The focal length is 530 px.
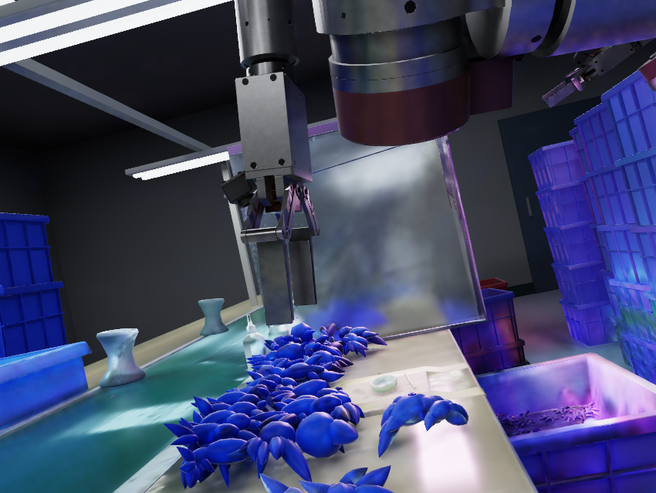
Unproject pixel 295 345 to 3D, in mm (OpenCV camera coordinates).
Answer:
(-45, 140, 761)

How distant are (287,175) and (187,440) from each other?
0.789ft

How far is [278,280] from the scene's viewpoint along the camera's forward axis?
41.1 centimetres

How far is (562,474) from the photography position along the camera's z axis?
917 millimetres

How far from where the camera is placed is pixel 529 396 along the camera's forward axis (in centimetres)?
129.7

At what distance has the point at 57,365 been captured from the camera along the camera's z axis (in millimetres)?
1029

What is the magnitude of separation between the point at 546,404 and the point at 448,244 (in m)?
0.614

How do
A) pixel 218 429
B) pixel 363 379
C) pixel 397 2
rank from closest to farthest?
pixel 397 2 → pixel 218 429 → pixel 363 379

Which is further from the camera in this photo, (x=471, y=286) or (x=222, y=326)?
(x=222, y=326)

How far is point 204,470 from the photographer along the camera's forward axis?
18.09 inches

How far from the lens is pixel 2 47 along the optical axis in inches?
40.97

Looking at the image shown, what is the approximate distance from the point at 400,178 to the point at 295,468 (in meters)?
0.626

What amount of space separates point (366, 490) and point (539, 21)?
0.290m

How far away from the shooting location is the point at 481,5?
0.837 ft

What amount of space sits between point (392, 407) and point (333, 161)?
587mm

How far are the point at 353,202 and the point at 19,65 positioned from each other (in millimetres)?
822

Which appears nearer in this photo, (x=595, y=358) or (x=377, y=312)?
(x=377, y=312)

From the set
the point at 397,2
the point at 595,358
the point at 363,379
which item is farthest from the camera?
the point at 595,358

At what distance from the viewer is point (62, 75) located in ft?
4.393

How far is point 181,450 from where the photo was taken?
1.405 ft

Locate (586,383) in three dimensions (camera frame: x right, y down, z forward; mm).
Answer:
(622, 330, 1283)

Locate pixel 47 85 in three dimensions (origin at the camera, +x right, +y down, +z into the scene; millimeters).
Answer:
(-686, -394, 1314)

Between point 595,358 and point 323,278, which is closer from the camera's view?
point 323,278
